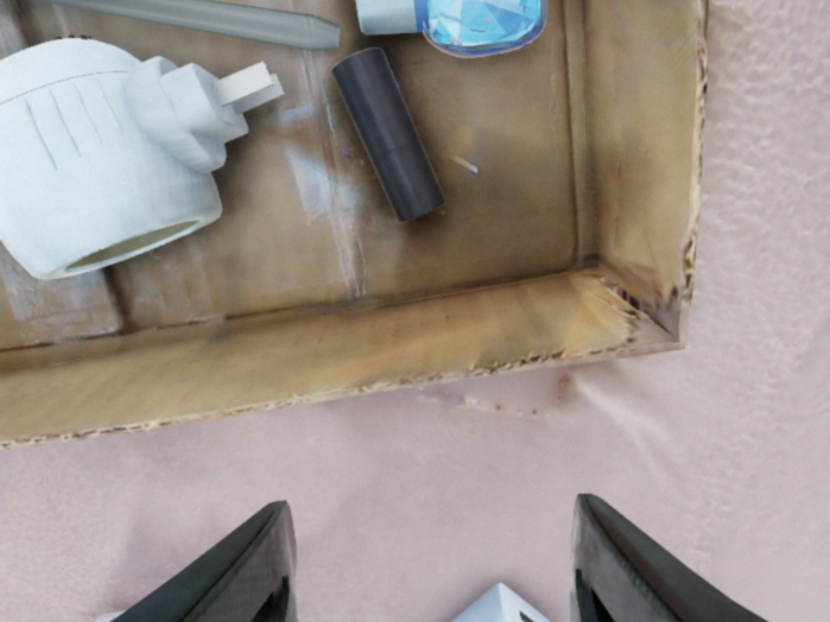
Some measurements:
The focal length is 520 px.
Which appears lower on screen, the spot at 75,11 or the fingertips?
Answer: the fingertips
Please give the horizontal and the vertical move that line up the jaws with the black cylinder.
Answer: left by 0.9 centimetres, up by 6.2 centimetres
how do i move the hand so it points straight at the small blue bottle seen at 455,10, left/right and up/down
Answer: right by 0.9 centimetres, up by 9.6 centimetres
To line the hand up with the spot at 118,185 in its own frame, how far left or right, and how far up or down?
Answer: left by 7.9 centimetres, up by 5.1 centimetres
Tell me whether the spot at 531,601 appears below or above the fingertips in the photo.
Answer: below
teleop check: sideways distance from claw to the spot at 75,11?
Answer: left by 10.9 centimetres
